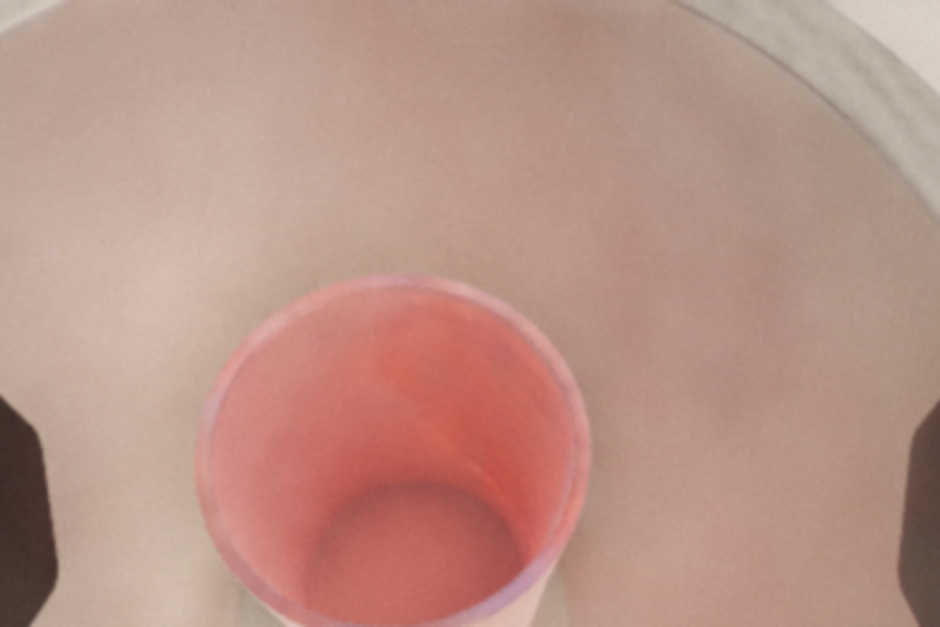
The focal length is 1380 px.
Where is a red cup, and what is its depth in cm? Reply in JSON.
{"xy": [354, 446], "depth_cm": 18.6}
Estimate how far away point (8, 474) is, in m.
0.088
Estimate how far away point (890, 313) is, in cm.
16.8
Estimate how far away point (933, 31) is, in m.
0.169
